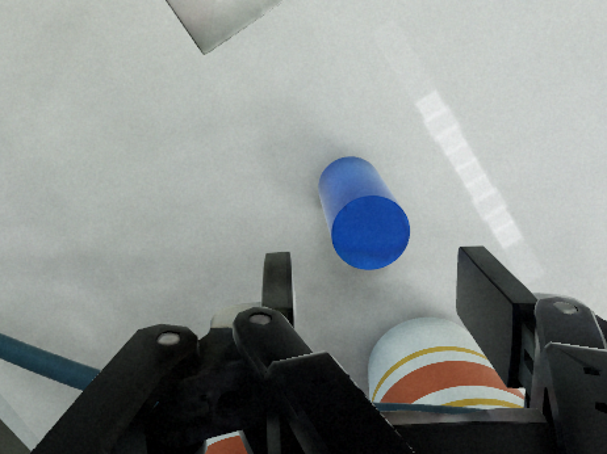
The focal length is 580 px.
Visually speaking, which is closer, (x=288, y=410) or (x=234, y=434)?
(x=288, y=410)

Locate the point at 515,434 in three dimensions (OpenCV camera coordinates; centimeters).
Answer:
(3.3, 3.2, 9.5)

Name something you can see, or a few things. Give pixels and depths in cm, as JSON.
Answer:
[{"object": "blue cylinder", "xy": [359, 210], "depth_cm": 21.4}, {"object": "dark teal cable", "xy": [36, 362], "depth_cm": 21.2}]

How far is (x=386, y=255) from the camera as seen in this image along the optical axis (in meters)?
0.220

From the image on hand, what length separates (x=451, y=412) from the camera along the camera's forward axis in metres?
0.183

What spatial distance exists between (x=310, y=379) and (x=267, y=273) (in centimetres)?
5.8

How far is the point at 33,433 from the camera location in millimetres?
315

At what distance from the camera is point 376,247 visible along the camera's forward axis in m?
0.219

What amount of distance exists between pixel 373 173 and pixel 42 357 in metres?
0.147

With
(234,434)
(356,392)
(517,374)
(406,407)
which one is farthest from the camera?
(234,434)

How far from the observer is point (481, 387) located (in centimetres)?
23.5

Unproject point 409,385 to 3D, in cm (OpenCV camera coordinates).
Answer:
(4.3, 6.5, 25.0)

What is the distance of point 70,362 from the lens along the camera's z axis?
211 mm

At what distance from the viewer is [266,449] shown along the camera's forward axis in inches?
4.70

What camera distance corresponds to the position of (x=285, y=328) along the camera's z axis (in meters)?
0.119

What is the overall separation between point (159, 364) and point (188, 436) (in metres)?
0.019

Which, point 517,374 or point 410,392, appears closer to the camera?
point 517,374

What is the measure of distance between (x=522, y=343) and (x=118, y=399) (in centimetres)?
8.8
